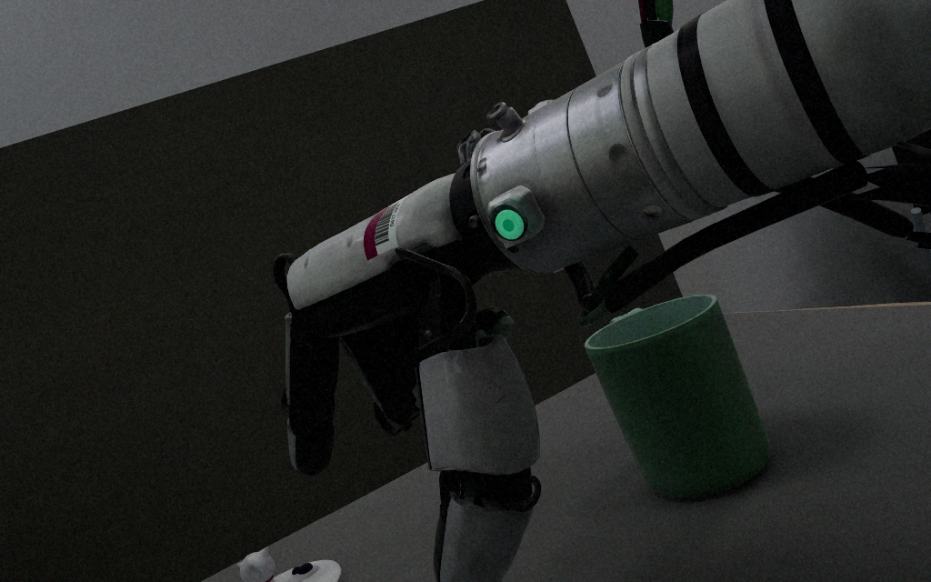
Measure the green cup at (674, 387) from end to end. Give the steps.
Physical size: about 12.8 cm
Opposite edges: (645, 308), (714, 493)
Size in pixels = sqrt((714 - 645)^2 + (493 - 308)^2) = 197 px
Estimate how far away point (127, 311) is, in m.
0.784
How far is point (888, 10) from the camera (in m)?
0.166
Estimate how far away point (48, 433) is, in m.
0.754
